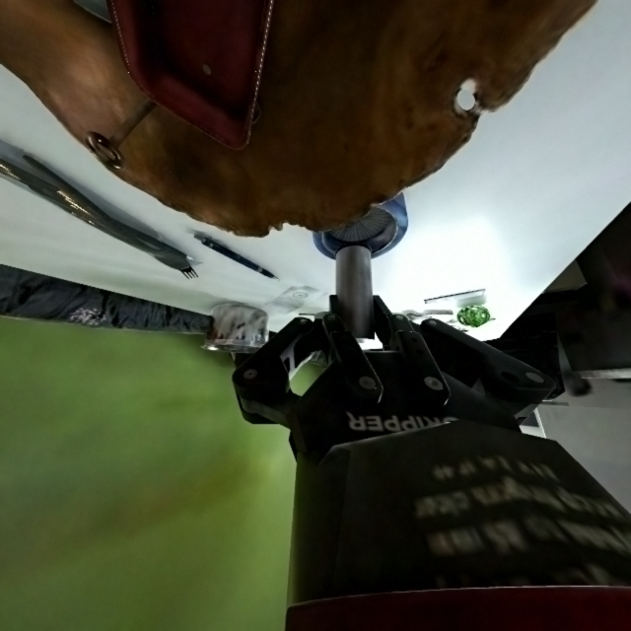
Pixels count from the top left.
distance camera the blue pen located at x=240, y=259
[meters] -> around 0.280 meters
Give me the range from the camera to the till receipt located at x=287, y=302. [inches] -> around 18.2 inches
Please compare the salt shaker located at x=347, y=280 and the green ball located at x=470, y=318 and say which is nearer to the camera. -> the salt shaker
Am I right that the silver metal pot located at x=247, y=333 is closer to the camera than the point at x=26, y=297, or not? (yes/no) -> yes
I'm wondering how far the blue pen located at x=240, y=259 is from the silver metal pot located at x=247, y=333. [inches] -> around 8.9 inches
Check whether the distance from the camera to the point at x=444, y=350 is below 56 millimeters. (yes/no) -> no
